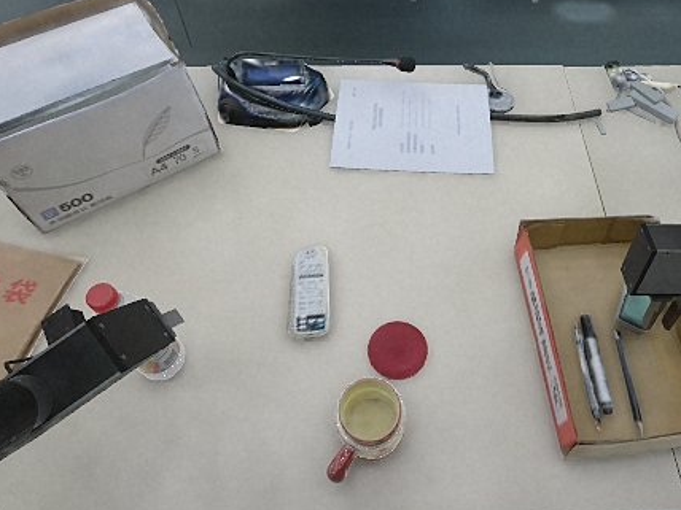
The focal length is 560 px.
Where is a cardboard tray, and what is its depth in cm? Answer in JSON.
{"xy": [568, 258], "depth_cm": 93.9}
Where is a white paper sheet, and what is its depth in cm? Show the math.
Pixel: (389, 135)
Endpoints: (336, 123), (491, 130)
Size in the image = √((491 - 336)² + (130 - 123)²) = 155 px
Actual size ≈ 29.5 cm
Distance = focal length × actual size / size in the image = 560 × 29.5 / 155 = 106.6 cm
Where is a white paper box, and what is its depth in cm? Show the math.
Pixel: (2, 64)
Endpoints: (30, 14), (115, 203)
Size in the image = √((115 - 30)² + (203 - 14)²) = 207 px
Actual size ≈ 33.2 cm
Distance = focal length × actual size / size in the image = 560 × 33.2 / 207 = 89.8 cm
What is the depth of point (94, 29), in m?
0.924
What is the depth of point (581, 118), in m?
1.106
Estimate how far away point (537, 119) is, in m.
1.097
